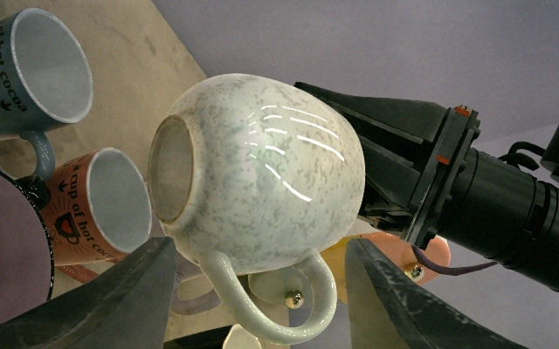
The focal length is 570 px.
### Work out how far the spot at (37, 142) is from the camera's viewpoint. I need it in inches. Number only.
13.1

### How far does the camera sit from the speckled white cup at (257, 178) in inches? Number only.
9.4

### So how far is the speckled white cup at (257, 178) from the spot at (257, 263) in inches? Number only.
1.7

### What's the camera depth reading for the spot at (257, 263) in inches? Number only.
10.2

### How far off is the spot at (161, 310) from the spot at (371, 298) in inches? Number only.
2.1

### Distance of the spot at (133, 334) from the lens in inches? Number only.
4.4

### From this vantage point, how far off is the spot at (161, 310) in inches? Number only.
5.3

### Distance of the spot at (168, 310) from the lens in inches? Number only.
5.7

